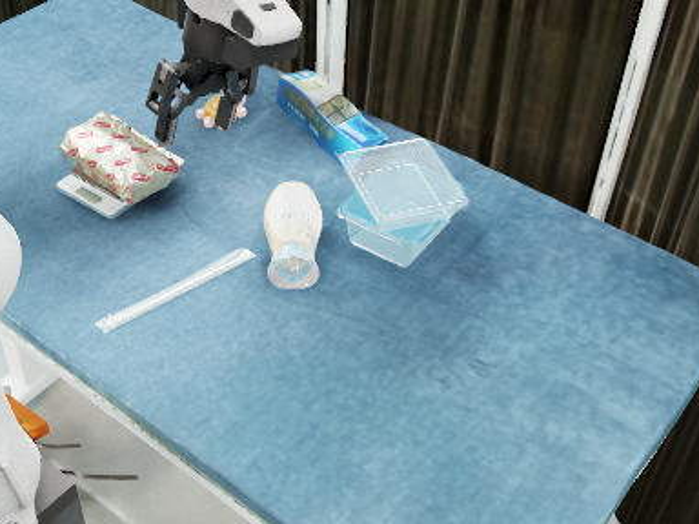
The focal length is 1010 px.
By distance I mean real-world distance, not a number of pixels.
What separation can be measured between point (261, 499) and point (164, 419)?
5.59 inches

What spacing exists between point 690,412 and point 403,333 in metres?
0.56

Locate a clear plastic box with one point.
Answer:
(412, 175)

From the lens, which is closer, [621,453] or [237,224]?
[621,453]

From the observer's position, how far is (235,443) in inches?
40.36

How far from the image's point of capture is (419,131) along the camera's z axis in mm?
1631

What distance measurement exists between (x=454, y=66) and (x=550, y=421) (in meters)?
0.66

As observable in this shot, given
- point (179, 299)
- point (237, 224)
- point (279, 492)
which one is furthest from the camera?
point (237, 224)

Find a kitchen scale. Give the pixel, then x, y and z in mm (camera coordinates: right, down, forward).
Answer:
(95, 199), at (-327, -81, 1283)

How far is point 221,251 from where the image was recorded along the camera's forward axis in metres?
1.24

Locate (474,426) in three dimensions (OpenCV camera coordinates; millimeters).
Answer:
(130, 172, 1055)

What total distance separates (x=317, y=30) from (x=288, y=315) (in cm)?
59.8

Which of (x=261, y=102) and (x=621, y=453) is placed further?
(x=261, y=102)

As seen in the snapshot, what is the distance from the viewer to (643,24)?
1.37 meters

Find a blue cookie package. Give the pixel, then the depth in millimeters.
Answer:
(324, 104), 1398 millimeters

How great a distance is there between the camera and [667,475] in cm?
156.6

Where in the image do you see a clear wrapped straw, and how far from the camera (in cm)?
(204,277), 118.8 cm

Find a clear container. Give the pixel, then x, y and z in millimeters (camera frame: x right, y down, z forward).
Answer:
(403,261), at (65, -1, 1216)

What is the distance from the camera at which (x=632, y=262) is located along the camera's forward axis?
125.1 cm

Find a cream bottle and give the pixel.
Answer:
(283, 224)

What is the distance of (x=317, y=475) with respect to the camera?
100.1 cm

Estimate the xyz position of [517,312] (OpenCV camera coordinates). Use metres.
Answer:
(0.196, 0.058, 1.181)

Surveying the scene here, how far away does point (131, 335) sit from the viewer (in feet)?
3.70
